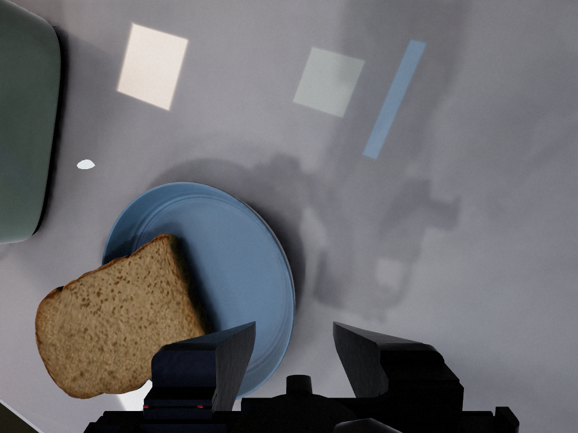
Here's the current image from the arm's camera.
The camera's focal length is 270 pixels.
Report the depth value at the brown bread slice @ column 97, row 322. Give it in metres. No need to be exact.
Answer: The camera is 0.26 m from the brown bread slice @ column 97, row 322.
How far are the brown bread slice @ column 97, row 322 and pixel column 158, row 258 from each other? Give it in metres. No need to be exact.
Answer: It's about 0.08 m.
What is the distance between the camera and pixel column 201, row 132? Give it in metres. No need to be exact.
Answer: Estimated at 0.27 m.
